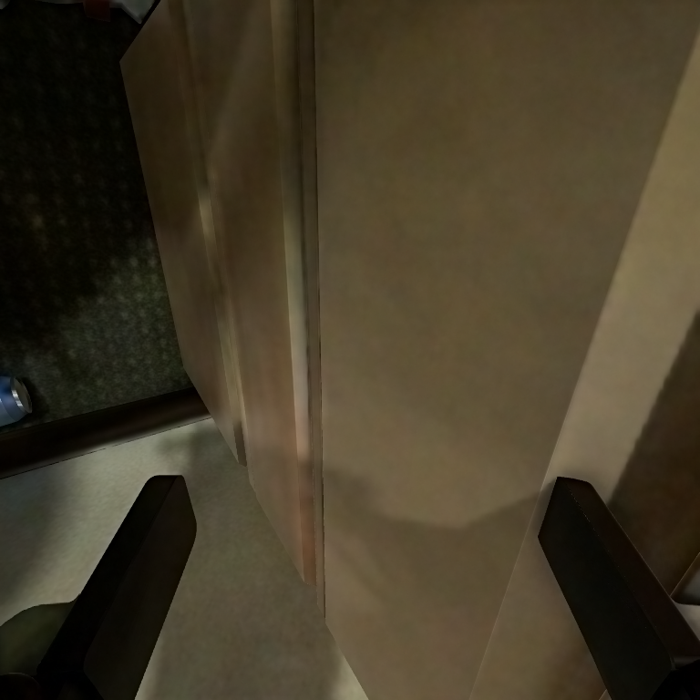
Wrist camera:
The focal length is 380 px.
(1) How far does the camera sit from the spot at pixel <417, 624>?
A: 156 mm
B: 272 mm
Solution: A: 156 mm
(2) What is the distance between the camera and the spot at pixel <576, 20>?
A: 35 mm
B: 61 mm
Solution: B: 61 mm
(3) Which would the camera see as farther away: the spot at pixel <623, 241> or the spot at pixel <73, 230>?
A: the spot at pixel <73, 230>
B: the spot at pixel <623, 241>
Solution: A: the spot at pixel <73, 230>
